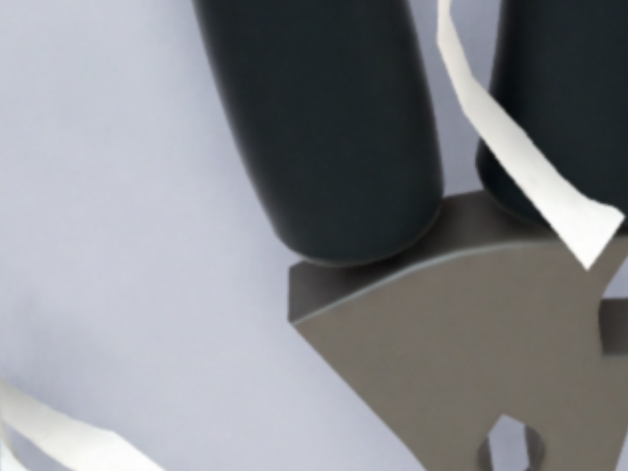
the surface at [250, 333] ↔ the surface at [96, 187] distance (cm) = 2.8
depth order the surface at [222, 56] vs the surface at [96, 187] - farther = surface at [96, 187]
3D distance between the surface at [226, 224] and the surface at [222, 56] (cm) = 3.7
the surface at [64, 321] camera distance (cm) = 19.6
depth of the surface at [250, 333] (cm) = 19.7
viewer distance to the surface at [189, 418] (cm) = 20.6
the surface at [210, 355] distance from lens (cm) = 19.9
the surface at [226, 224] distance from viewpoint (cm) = 18.7
